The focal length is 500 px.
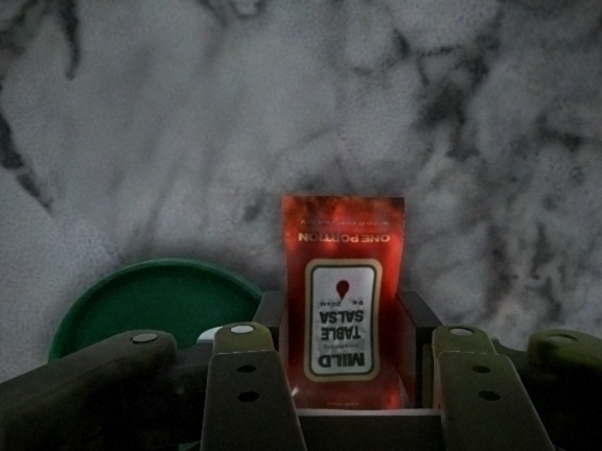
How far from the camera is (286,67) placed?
0.163m

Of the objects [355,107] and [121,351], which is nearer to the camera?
[121,351]

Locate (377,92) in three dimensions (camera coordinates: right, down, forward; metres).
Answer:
(0.025, -0.044, 0.162)

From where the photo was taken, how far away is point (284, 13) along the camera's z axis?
0.527 feet

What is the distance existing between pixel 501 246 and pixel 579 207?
29 mm

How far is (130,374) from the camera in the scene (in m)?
0.091

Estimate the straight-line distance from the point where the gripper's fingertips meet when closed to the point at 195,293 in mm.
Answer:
51

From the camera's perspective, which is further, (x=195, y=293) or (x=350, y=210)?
(x=195, y=293)

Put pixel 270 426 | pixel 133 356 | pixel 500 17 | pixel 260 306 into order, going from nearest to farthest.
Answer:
pixel 270 426
pixel 133 356
pixel 260 306
pixel 500 17

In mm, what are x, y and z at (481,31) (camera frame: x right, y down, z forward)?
(58, -62, 158)

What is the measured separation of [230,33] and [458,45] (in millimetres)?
74

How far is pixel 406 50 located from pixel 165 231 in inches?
3.93

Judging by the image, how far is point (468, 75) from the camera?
160 millimetres

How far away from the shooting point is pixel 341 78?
0.162 metres

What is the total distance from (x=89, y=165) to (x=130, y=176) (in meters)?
0.014

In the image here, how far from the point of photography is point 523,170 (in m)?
0.163

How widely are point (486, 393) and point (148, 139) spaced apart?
137 millimetres

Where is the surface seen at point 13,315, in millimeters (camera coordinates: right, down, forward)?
(-100, 32, 178)

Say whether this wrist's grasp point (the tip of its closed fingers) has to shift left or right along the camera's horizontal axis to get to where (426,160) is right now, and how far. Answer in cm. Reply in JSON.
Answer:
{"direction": "right", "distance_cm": 2.9}

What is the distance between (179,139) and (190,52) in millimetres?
28

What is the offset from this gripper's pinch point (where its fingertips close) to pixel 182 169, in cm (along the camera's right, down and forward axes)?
(-5.2, -4.9, 1.8)

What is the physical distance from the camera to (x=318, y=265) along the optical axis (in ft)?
0.466

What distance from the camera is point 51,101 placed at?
168mm

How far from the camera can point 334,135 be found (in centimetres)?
16.5

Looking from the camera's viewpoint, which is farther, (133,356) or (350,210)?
(350,210)

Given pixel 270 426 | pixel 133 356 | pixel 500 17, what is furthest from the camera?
pixel 500 17

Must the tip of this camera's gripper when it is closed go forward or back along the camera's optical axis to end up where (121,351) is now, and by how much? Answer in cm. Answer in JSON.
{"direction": "back", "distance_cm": 5.7}
